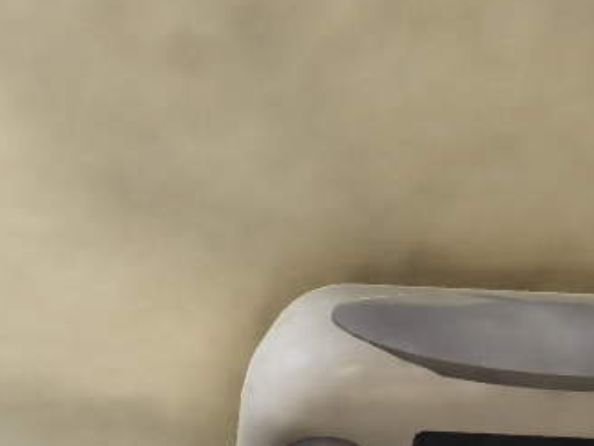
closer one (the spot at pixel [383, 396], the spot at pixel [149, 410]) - The spot at pixel [383, 396]
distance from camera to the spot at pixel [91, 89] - 4.8in
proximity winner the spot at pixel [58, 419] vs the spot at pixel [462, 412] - The spot at pixel [462, 412]
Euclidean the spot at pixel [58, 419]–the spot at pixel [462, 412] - 2.3in
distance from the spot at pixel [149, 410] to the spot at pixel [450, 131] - 2.1in
